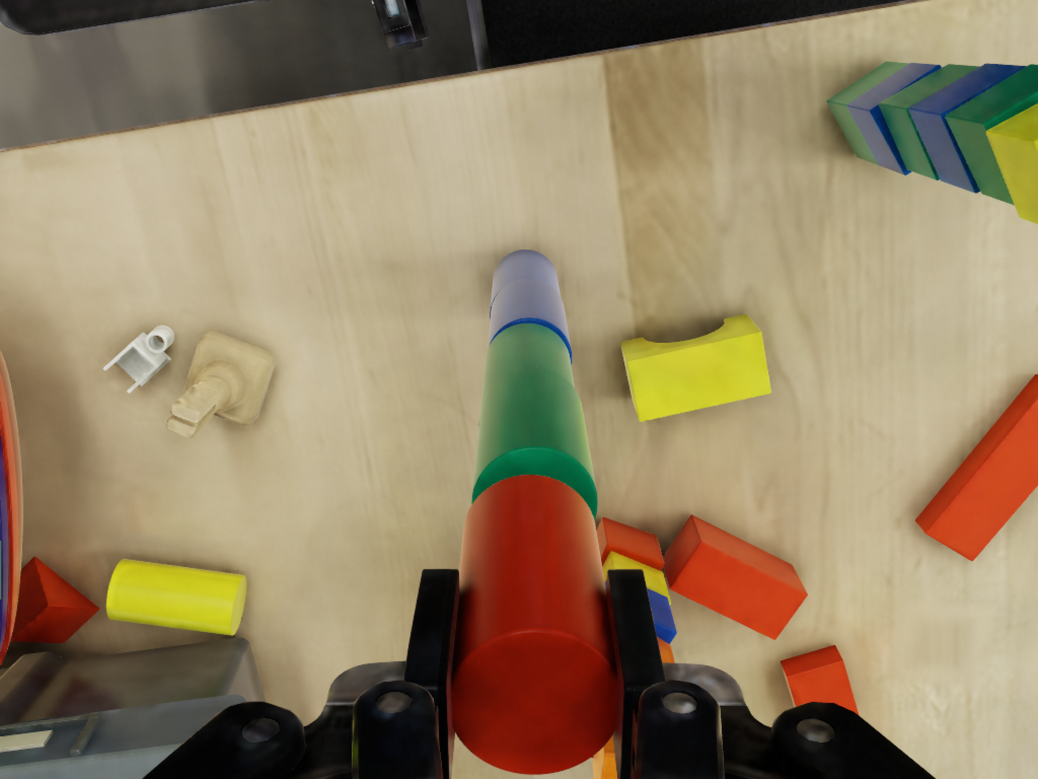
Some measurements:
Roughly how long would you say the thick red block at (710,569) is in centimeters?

6.6 cm

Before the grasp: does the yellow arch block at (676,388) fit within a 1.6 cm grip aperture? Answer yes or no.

no

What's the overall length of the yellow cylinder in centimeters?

6.4 cm

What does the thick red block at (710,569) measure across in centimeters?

3.9 cm

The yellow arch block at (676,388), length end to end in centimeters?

6.0 cm

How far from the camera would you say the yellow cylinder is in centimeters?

48.6 cm

